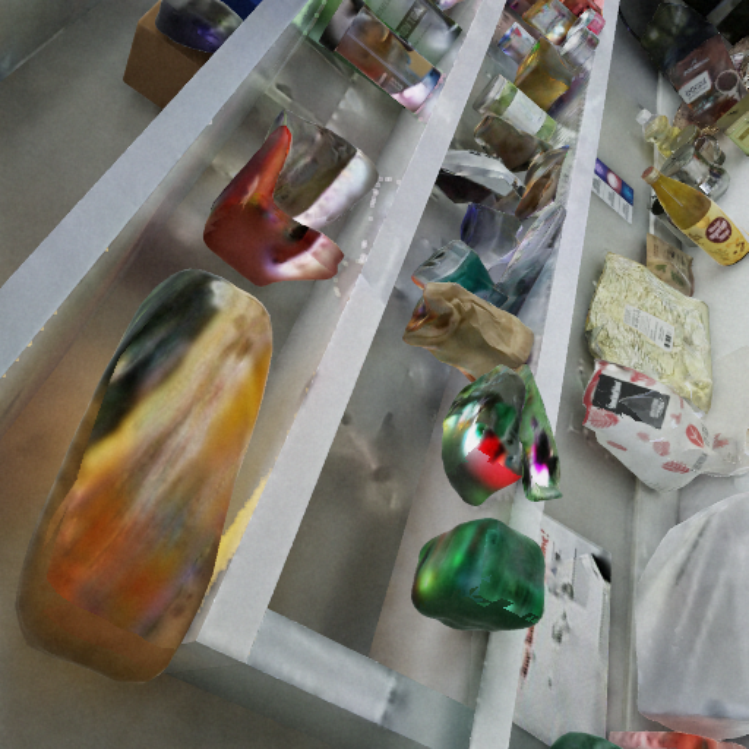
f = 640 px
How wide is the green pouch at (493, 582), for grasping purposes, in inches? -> 4.4 inches
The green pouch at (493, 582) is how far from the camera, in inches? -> 20.0 inches
